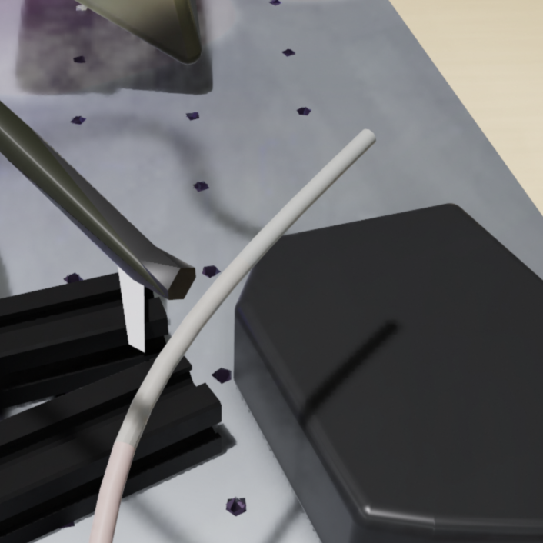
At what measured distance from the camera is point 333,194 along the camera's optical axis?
308mm

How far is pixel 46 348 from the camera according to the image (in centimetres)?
23.1

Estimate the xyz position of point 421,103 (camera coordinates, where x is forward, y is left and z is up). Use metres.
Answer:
(0.348, -0.054, 0.061)

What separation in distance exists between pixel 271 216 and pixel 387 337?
0.293ft

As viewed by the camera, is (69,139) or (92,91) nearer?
(69,139)

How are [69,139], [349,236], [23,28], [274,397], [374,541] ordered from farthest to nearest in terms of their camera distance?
[23,28] > [69,139] > [349,236] > [274,397] > [374,541]

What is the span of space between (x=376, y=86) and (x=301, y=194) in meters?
0.204

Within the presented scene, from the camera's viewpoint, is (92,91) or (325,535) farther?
(92,91)

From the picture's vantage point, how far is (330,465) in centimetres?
19.6

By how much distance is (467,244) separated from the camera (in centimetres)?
24.5

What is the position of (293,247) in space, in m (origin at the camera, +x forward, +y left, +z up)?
(0.242, -0.006, 0.006)

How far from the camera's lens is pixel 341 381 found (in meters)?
0.210

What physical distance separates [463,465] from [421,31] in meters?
0.258

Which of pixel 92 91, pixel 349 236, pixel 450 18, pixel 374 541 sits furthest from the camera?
pixel 450 18

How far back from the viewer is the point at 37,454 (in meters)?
0.207

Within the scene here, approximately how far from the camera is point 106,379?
0.223 m

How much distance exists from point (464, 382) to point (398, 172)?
0.121 meters

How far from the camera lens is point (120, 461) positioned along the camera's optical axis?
0.440ft

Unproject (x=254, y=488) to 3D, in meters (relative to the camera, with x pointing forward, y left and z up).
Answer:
(0.227, 0.004, -0.052)

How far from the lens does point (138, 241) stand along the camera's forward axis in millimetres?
83

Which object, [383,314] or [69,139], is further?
[69,139]

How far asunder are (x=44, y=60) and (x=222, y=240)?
0.121 m

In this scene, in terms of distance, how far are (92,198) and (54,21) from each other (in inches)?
12.54
